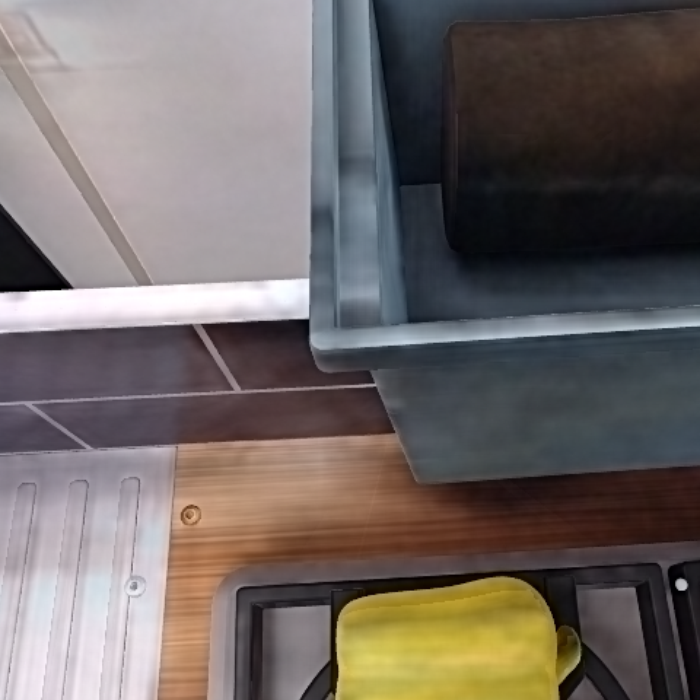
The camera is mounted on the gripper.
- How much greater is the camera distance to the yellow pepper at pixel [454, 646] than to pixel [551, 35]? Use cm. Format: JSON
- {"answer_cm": 2.2}
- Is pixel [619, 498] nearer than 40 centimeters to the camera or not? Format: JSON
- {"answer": true}
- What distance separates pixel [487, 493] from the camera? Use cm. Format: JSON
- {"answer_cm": 25.6}
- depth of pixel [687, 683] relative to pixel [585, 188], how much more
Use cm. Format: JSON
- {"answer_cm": 6.5}
